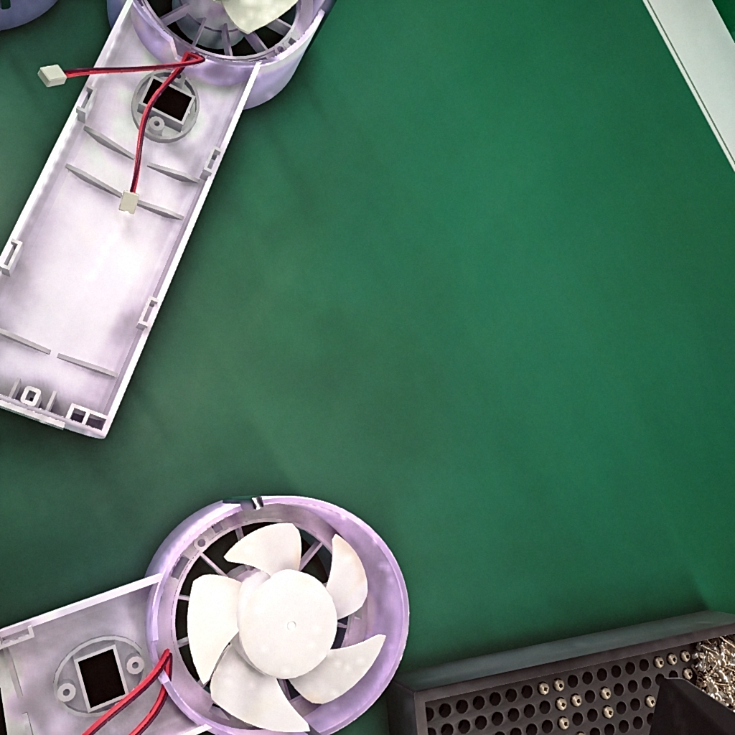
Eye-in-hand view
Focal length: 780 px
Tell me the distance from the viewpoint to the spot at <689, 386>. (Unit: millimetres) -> 312mm, roughly.
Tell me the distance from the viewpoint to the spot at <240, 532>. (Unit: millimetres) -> 218mm, roughly.
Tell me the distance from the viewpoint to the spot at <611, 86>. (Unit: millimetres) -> 323mm, roughly.
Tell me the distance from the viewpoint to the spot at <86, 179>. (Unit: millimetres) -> 218mm, roughly.
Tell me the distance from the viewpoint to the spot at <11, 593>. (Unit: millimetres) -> 212mm, roughly.
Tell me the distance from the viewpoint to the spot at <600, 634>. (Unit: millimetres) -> 273mm, roughly.
